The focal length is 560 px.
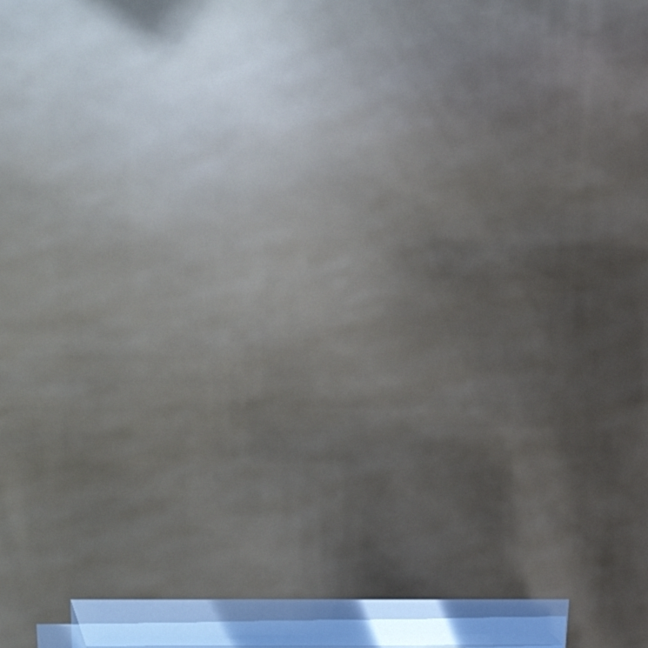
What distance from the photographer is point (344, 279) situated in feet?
0.28

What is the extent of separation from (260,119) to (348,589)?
75 millimetres

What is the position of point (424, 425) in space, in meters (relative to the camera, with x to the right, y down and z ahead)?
(0.016, 0.016, 0.087)

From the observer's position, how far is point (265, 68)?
0.266 ft

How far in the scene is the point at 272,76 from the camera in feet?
0.27

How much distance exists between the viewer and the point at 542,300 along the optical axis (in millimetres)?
86

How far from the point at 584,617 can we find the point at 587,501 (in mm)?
20

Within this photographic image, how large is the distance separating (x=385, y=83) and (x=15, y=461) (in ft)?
0.26

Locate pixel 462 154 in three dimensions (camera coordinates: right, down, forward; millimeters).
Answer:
(21, -25, 83)

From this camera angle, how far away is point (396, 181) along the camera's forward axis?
83mm

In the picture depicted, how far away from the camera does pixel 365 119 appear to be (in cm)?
8.2

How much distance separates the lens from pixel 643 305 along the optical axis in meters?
0.09

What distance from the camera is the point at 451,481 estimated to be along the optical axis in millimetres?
89

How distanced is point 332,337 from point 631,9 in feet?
0.21

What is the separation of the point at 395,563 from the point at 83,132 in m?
0.08

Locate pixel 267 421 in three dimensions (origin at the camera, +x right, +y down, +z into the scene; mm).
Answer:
(-9, 15, 87)

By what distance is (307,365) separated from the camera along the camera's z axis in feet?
0.28

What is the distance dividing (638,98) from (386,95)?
0.04 metres
